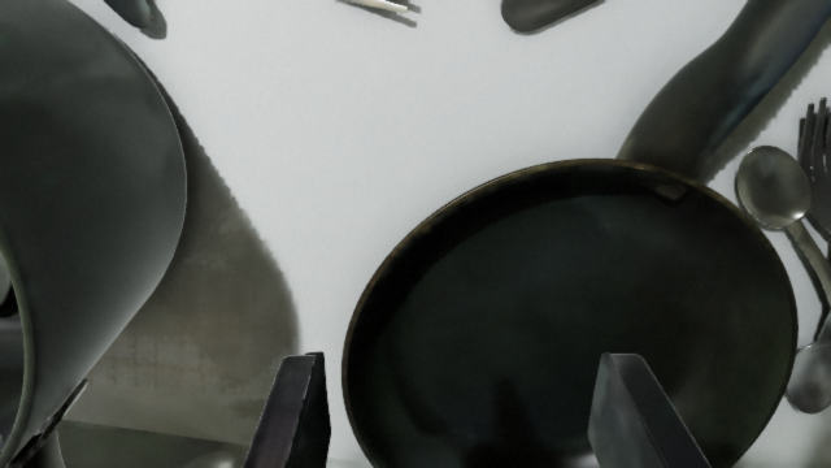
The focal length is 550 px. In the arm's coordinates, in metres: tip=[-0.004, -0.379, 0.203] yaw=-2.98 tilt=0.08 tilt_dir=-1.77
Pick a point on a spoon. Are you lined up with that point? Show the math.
Spoon: at (790, 194)
Going straight down, the gripper lands at: (425, 169)
Gap right in the image ≈ 0.169 m
Gap up in the image ≈ -0.012 m
Image right, in the arm's axes = (cos(yaw), sin(yaw)) = (cos(-2.98), sin(-2.98)) = (-0.987, -0.161)
Image up, in the arm's axes = (-sin(yaw), cos(yaw)) = (0.161, -0.987)
Move = gap right × image right + gap up × image up = 0.169 × (-0.987, -0.161) + (-0.012) × (0.161, -0.987) = (-0.169, -0.015) m
Target = tip + move = (-0.004, -0.379) + (-0.169, -0.015) = (-0.173, -0.394) m
Distance to move = √((-0.169)² + (-0.015)²) = 0.170 m
Lined up (within 0.02 m)? 0.170 ≥ 0.02, so no
